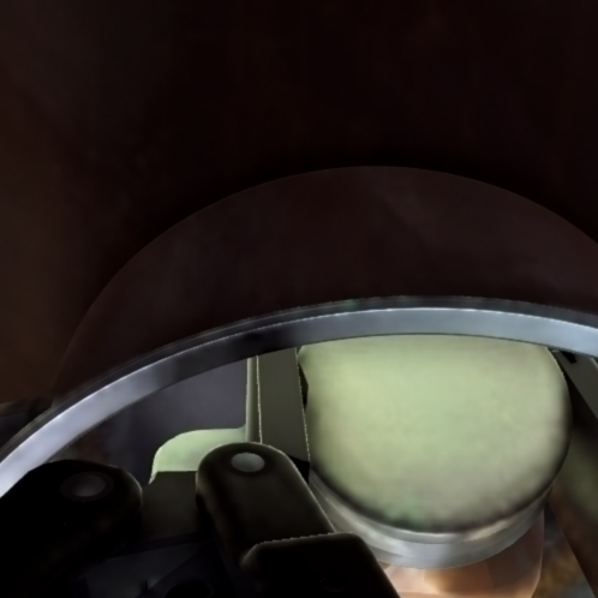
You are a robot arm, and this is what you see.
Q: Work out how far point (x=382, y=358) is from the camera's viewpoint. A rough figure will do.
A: The distance between the lens and point (x=382, y=358) is 6 inches.
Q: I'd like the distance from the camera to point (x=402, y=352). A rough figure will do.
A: The distance between the camera and point (x=402, y=352) comes out to 6 inches.
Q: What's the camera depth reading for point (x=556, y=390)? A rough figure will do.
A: Measured from the camera, point (x=556, y=390) is 6 inches away.
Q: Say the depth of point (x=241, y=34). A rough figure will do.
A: In this image, the depth of point (x=241, y=34) is roughly 8 inches.
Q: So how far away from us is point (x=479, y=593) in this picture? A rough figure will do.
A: From the viewpoint of this photo, point (x=479, y=593) is 6 inches away.
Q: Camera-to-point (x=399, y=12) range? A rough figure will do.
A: From the viewpoint of this photo, point (x=399, y=12) is 8 inches away.
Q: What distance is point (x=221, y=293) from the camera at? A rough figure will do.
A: Measured from the camera, point (x=221, y=293) is 6 inches away.
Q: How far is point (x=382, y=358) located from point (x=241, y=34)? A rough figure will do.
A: Measured in 3D, the distance from point (x=382, y=358) to point (x=241, y=34) is 3 inches.
